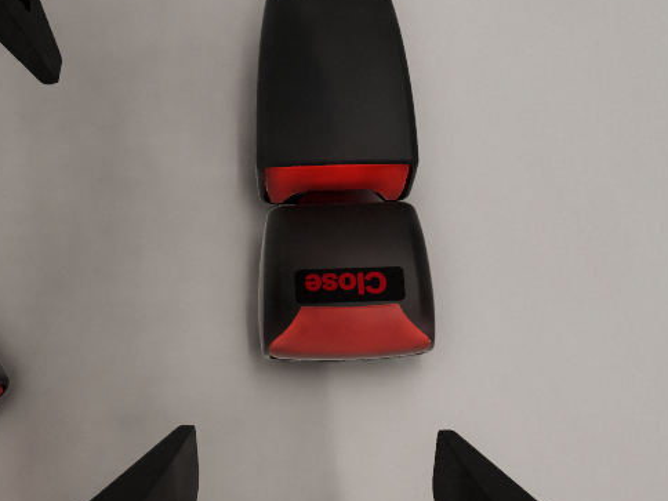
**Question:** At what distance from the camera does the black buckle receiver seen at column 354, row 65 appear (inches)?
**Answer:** 7.1

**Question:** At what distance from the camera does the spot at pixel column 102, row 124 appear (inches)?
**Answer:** 8.1

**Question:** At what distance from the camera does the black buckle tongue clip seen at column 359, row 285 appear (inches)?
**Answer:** 6.3

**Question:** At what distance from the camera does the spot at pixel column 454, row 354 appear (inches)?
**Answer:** 7.4

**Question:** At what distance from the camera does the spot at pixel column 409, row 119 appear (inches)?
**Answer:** 6.9

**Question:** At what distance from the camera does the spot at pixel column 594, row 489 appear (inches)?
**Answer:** 7.0

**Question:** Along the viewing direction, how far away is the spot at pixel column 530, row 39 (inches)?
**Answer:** 8.8

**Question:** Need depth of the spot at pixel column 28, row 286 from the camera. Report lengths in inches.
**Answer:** 7.4

